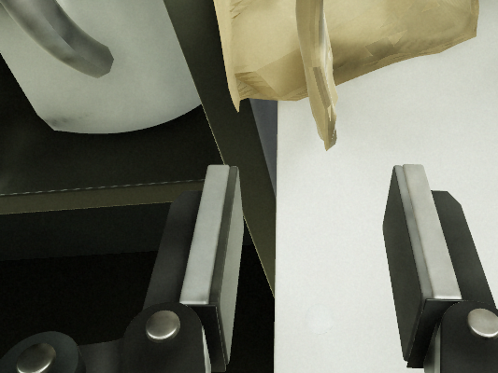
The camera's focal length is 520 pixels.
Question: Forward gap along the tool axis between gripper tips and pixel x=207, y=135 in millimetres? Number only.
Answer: 226

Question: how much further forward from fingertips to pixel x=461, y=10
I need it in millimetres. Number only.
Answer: 169

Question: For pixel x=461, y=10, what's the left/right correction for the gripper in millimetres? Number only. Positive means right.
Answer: +81

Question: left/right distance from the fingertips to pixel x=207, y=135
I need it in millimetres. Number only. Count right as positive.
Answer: -73

